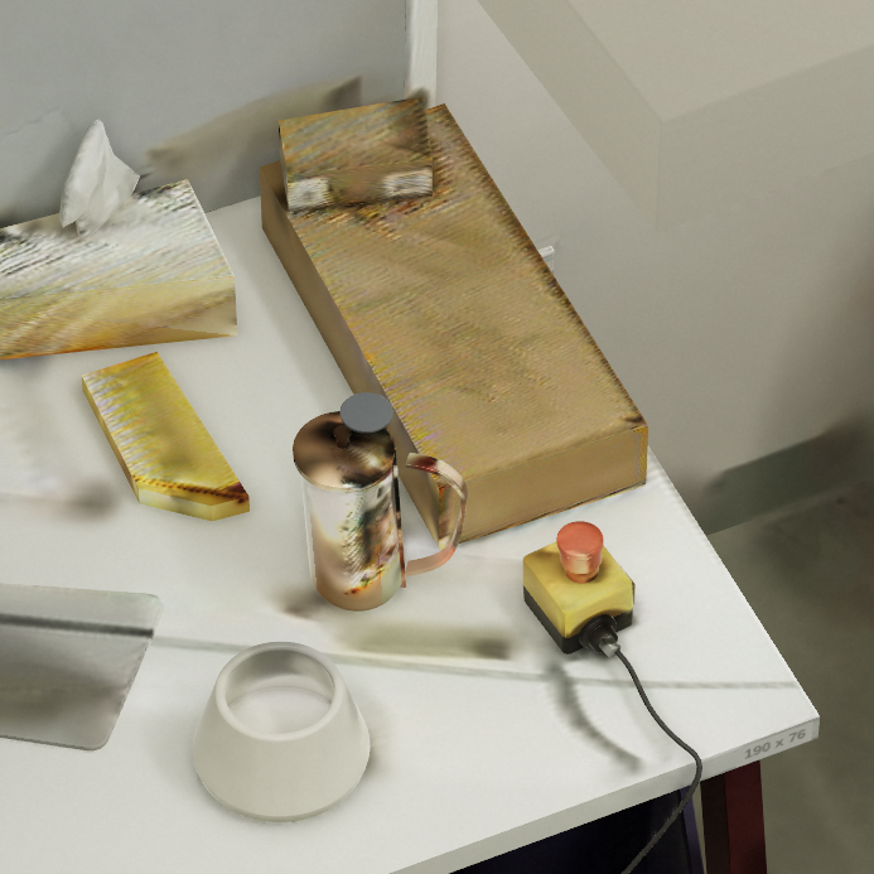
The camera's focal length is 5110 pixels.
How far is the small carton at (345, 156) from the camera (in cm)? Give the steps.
True span ≈ 13.4 cm
Edge pixels: (281, 165), (429, 146)
Span in the image = sqrt((429 - 281)^2 + (165 - 146)^2) = 149 px
Depth = focal length * true span / span in the image = 5110 * 13.4 / 149 = 459.6 cm
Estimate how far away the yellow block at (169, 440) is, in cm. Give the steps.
True span ≈ 8.2 cm
Edge pixels: (123, 470), (200, 421)
Span in the image = sqrt((200 - 123)^2 + (470 - 421)^2) = 91 px
Depth = focal length * true span / span in the image = 5110 * 8.2 / 91 = 460.5 cm
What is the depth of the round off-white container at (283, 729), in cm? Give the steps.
True span ≈ 14.6 cm
Edge pixels: (235, 656), (315, 815)
Span in the image = sqrt((315 - 235)^2 + (815 - 656)^2) = 178 px
Depth = focal length * true span / span in the image = 5110 * 14.6 / 178 = 419.1 cm
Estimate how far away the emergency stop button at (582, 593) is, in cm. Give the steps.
True span ≈ 9.9 cm
Edge pixels: (547, 546), (617, 640)
Span in the image = sqrt((617 - 547)^2 + (640 - 546)^2) = 117 px
Depth = focal length * true span / span in the image = 5110 * 9.9 / 117 = 432.4 cm
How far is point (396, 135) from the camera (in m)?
4.576
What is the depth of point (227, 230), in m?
4.662
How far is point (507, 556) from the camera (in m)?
4.394
